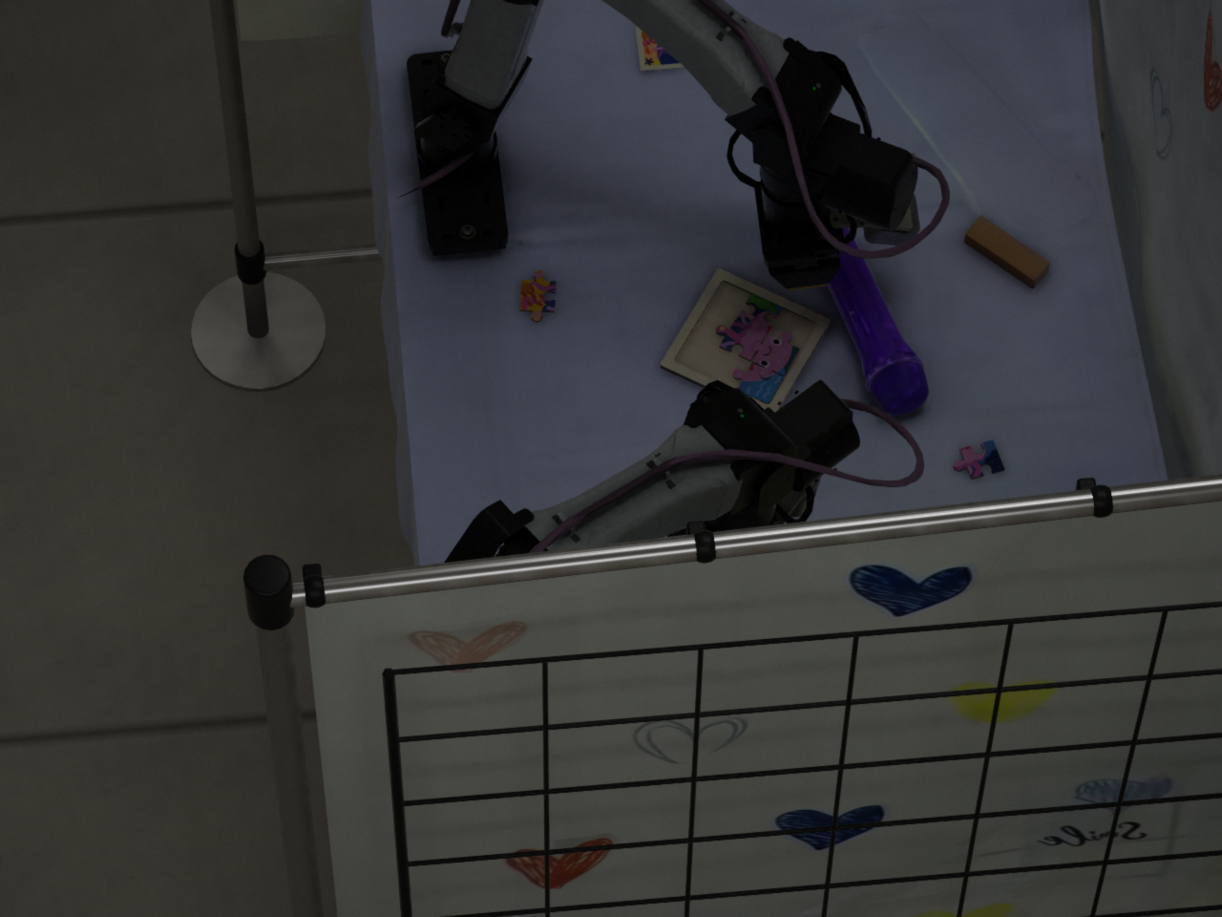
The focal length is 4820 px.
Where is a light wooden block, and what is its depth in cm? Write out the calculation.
Pixel: (997, 250)
Endpoints: (970, 227), (1043, 277)
Size in the image = √((1043 − 970)² + (277 − 227)²) = 88 px
Actual size ≈ 7.7 cm
Depth = focal length × actual size ÷ size in the image = 4820 × 7.7 ÷ 88 = 421.8 cm
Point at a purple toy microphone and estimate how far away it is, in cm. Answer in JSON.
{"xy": [853, 290], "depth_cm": 408.9}
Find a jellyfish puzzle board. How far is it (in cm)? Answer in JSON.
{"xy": [732, 293], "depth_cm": 413.0}
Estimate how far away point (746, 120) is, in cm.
385.5
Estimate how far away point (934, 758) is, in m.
3.260
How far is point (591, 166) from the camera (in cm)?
419.5
